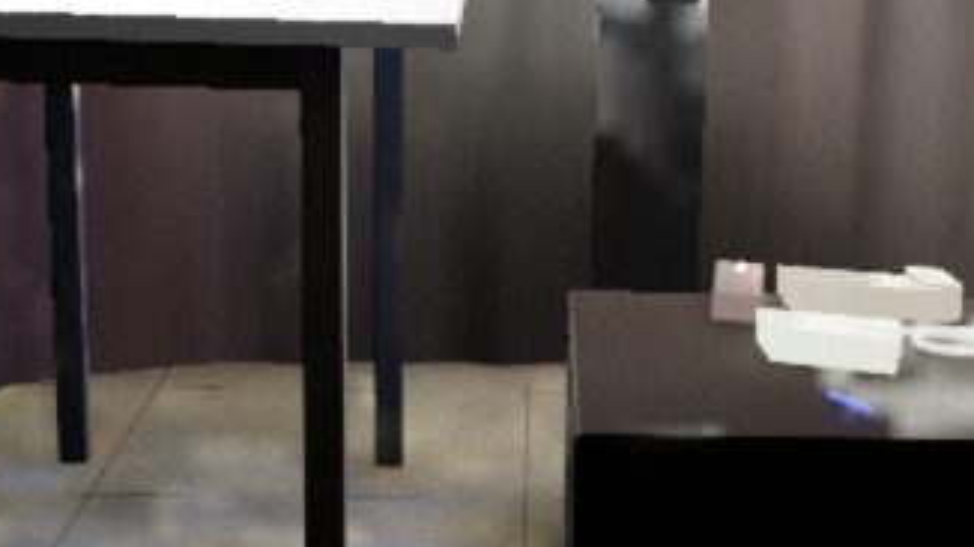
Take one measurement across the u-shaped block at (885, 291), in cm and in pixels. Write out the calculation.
Physical size ≈ 21.1 cm
Edges: (777, 284), (962, 296)
Apparent size = sqrt((962 - 777)^2 + (296 - 284)^2) = 185 px
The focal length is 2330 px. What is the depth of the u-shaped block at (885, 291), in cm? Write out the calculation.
Depth = focal length * physical size / apparent size = 2330 * 21.1 / 185 = 265.7 cm
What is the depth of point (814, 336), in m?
2.331
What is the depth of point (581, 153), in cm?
392.4
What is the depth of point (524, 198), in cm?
392.3
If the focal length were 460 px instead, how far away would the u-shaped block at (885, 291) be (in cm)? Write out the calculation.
Depth = focal length * physical size / apparent size = 460 * 21.1 / 185 = 52.5 cm
